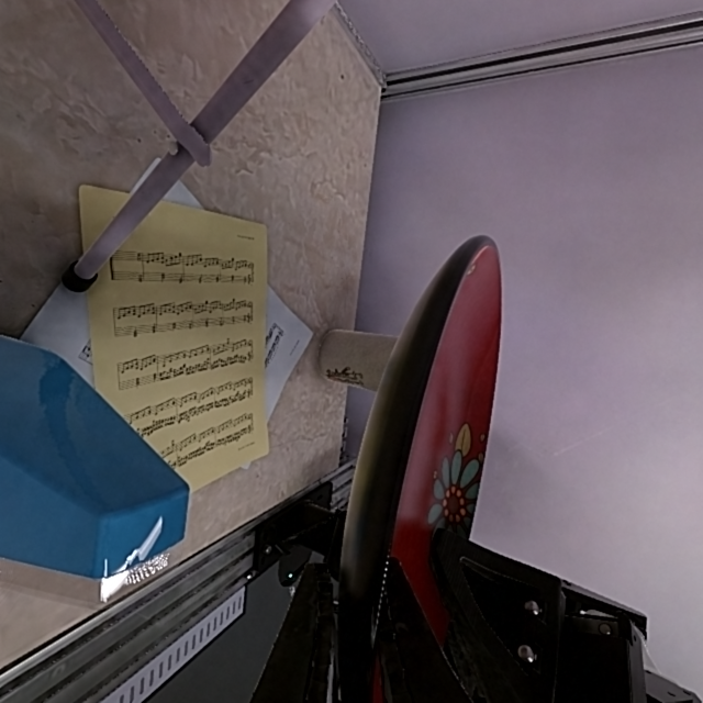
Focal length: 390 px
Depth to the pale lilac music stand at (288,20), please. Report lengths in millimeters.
161 millimeters
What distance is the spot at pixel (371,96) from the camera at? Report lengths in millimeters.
660 millimeters
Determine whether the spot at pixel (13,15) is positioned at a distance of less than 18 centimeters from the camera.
No
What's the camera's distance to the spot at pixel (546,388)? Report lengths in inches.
25.6 inches
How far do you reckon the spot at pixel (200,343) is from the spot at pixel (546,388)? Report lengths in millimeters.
549 millimeters
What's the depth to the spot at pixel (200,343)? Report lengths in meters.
0.407 meters
